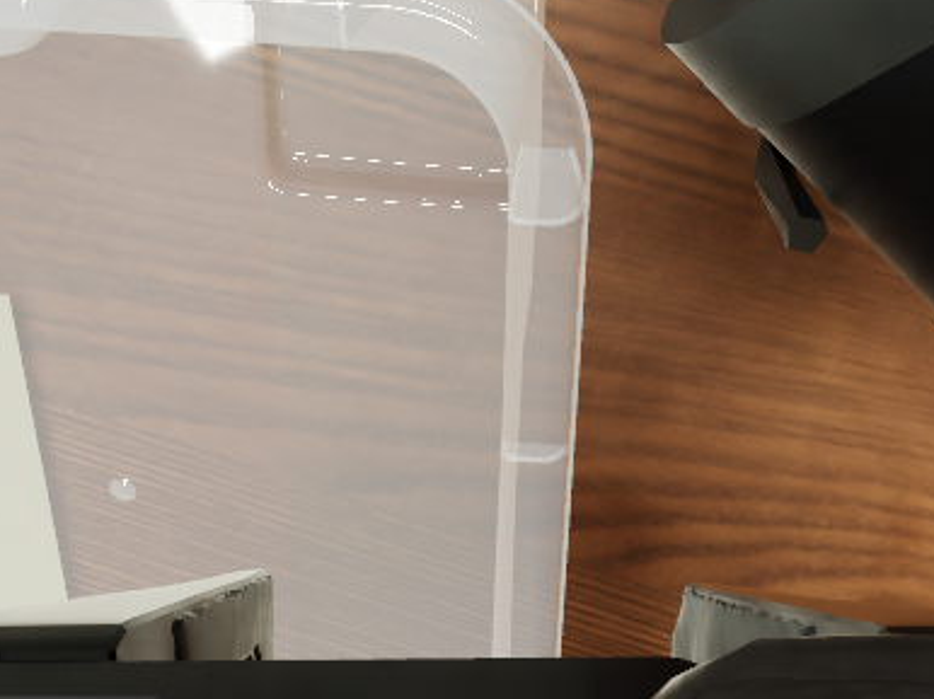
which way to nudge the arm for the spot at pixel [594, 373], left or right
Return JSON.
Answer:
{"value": "right"}
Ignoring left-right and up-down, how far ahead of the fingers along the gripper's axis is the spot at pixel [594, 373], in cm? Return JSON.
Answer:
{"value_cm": 17.0}
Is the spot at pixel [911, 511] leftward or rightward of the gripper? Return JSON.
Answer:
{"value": "right"}
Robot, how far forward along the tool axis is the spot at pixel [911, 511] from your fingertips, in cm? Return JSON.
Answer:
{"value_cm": 16.4}
